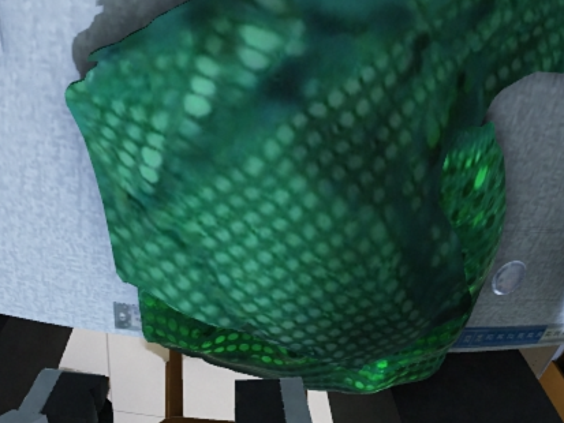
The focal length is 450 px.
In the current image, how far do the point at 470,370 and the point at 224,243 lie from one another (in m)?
0.27

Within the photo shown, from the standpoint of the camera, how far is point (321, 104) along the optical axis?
0.552 feet

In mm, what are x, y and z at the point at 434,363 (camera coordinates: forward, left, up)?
(279, -103, -101)

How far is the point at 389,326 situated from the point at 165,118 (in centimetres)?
14.8

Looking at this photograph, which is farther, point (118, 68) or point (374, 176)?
point (374, 176)

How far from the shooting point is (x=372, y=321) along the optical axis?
0.712 ft

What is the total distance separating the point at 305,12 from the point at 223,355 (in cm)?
19.6

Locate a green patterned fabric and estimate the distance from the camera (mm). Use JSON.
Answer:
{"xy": [305, 32], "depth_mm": 149}

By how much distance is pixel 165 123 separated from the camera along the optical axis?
0.517 feet

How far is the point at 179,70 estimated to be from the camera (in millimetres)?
150

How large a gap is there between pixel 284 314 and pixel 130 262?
7.4 cm

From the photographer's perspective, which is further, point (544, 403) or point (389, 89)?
point (544, 403)

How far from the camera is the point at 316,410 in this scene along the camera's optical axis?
1.49 meters

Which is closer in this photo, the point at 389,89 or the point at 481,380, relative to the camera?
the point at 389,89

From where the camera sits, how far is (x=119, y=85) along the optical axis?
15.4 cm

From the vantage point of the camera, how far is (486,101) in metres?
0.20

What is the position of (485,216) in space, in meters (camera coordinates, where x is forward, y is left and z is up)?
(0.213, -0.103, -0.004)

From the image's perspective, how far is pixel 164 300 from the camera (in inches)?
7.76
